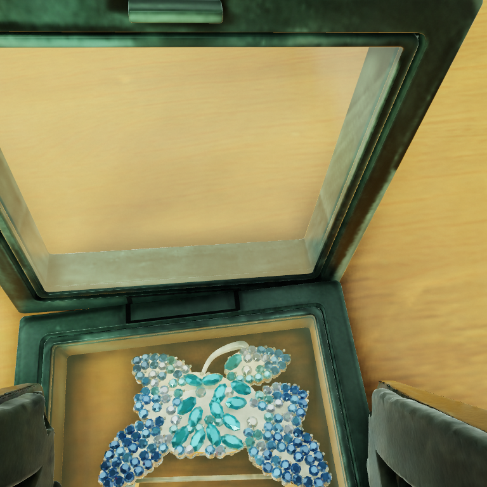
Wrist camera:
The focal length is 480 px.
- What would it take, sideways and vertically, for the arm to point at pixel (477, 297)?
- Right 0.060 metres, then up 0.010 metres.
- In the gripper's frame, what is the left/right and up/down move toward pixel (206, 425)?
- Left 0.002 metres, then down 0.006 metres.
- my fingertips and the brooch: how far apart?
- 0.016 metres.
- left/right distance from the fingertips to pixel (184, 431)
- Left 0.006 metres.
